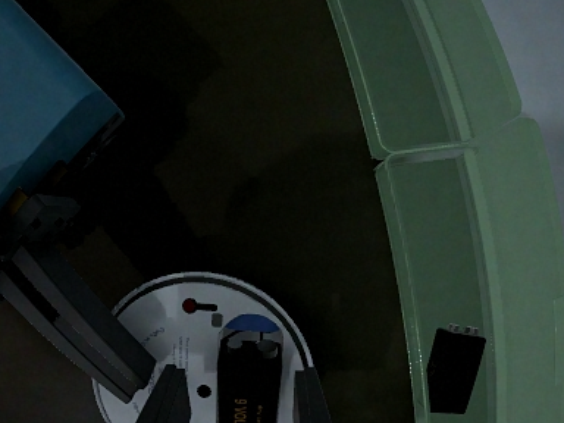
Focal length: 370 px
the black battery near (x=238, y=392) depth (from camera) = 14.0 cm
end effector to the green plastic box near (x=467, y=210) axial = 8.1 cm
Euclidean distance to the spot at pixel (x=179, y=341) from fingertips = 3.8 cm
TCP vertical move in camera frame for the green plastic box near (x=467, y=210) = up
left or right from the fingertips to the green plastic box near (x=467, y=210) = right
